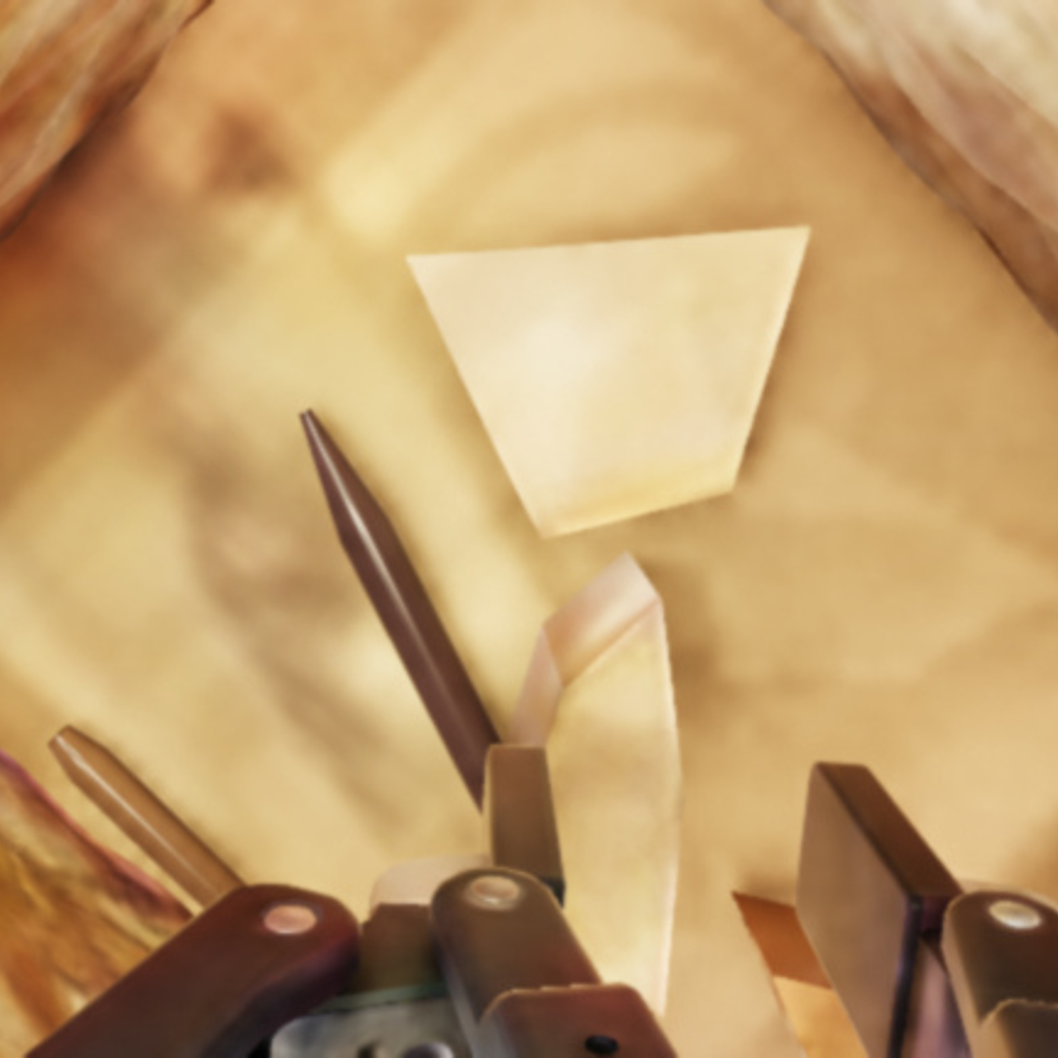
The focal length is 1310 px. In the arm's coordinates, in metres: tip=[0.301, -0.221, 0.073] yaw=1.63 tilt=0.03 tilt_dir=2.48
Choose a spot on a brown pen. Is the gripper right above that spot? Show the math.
Brown pen: at (155, 819)
Where the gripper would land: (648, 778)
Gap right in the image ≈ -0.073 m
Gap up in the image ≈ -0.021 m
Image right, in the arm's axes = (cos(yaw), sin(yaw)) = (cos(1.63), sin(1.63)) = (-0.059, 0.998)
Image up, in the arm's axes = (-sin(yaw), cos(yaw)) = (-0.998, -0.059)
Move = gap right × image right + gap up × image up = -0.073 × (-0.059, 0.998) + (-0.021) × (-0.998, -0.059) = (0.025, -0.072) m
New position = tip + move = (0.301, -0.221) + (0.025, -0.072) = (0.326, -0.293) m
Length of the move = √(0.025² + (-0.072)²) = 0.076 m
Lined up (within 0.02 m)? 0.076 ≥ 0.02, so no
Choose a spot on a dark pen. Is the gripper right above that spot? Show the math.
Dark pen: at (427, 657)
Where the gripper would land: (648, 778)
Gap right in the image ≈ -0.032 m
Gap up in the image ≈ 0.009 m
Image right, in the arm's axes = (cos(yaw), sin(yaw)) = (cos(1.63), sin(1.63)) = (-0.059, 0.998)
Image up, in the arm's axes = (-sin(yaw), cos(yaw)) = (-0.998, -0.059)
Move = gap right × image right + gap up × image up = -0.032 × (-0.059, 0.998) + 0.009 × (-0.998, -0.059) = (-0.007, -0.032) m
New position = tip + move = (0.301, -0.221) + (-0.007, -0.032) = (0.294, -0.253) m
Length of the move = √((-0.007)² + (-0.032)²) = 0.033 m
Lined up (within 0.02 m)? 0.033 ≥ 0.02, so no
